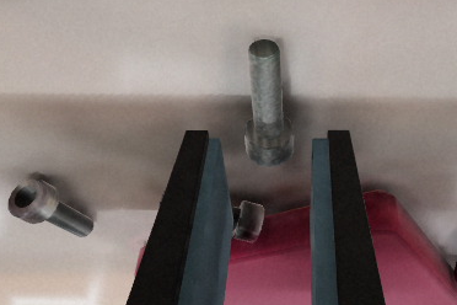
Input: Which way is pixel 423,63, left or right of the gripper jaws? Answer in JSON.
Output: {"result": "right"}
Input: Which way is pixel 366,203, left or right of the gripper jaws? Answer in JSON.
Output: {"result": "right"}
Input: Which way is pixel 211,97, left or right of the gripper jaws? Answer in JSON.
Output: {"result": "left"}
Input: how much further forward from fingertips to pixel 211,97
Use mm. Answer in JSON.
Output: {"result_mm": 6}
